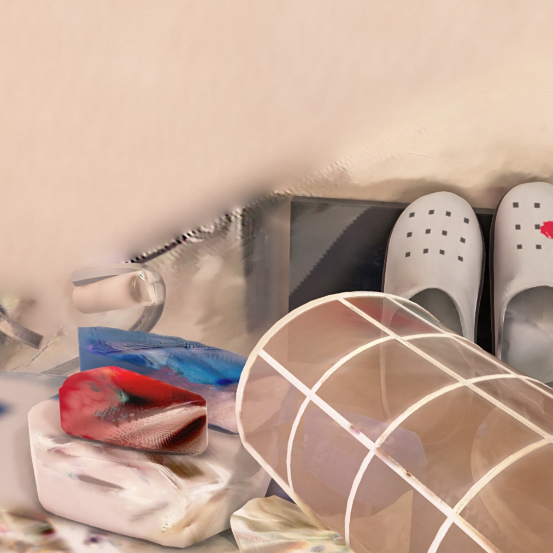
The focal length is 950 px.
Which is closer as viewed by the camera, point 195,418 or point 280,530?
point 280,530

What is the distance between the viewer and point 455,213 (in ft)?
3.20

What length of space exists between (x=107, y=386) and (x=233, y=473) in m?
0.14

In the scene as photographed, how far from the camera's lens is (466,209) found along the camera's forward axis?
3.221 feet

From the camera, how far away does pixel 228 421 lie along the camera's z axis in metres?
0.88

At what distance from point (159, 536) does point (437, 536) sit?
0.31 m

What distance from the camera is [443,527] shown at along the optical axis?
56.7 cm

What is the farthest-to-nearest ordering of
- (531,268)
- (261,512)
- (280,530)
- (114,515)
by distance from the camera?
1. (531,268)
2. (114,515)
3. (261,512)
4. (280,530)

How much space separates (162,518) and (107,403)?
116 mm

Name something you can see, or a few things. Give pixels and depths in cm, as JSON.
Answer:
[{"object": "grey clog", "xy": [538, 237], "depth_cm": 95.1}, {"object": "red packet", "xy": [151, 404], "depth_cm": 83.7}]

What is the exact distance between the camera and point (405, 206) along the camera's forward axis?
3.387ft

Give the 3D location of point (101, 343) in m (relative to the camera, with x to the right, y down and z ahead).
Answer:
(-0.174, 0.067, 0.951)

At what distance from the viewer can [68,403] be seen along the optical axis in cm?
86.3

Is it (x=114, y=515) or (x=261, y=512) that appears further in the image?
(x=114, y=515)

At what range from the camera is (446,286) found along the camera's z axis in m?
0.92

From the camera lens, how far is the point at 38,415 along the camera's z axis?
917 mm

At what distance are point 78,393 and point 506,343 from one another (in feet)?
1.39

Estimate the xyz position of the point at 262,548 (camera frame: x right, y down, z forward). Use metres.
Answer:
(-0.010, 0.188, 0.664)
